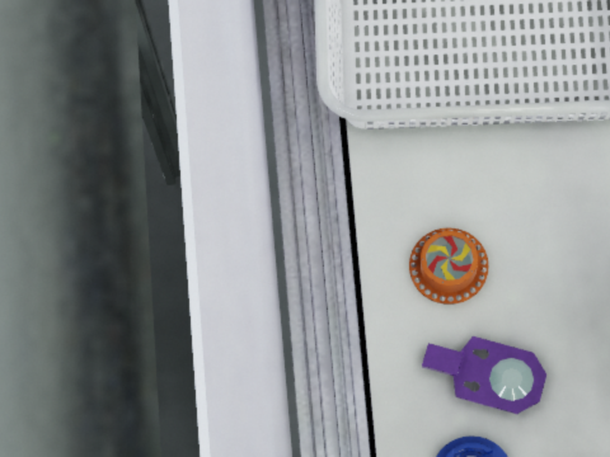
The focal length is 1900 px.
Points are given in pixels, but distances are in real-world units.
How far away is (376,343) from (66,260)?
1.782ft

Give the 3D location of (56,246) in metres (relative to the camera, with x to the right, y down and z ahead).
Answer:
(-0.180, 0.013, 1.377)

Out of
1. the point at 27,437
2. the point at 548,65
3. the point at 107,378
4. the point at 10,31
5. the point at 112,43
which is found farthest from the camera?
the point at 548,65

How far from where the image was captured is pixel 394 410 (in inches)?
73.67

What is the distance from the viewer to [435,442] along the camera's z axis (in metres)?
1.86

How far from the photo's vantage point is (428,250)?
6.201 ft

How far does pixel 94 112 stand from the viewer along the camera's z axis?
1.66m

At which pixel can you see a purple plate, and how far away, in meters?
[507,378], 1.857 meters

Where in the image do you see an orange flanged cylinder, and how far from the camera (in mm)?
(433, 262), 1886 mm

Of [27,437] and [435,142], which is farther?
[435,142]

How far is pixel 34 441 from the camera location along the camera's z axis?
121.4cm

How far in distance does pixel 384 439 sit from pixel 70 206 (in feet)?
1.72

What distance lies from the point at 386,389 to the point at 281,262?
2.813 feet

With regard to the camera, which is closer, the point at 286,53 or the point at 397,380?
the point at 397,380

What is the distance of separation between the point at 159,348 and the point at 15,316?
1.51m

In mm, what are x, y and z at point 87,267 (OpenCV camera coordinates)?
(-175, 31, 1525)

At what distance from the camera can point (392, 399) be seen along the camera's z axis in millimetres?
1875

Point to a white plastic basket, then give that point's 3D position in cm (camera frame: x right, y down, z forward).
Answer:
[343, 59], at (4.0, -17.7, 198.0)

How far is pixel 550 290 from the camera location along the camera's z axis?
6.237 feet

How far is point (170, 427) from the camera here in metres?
2.65
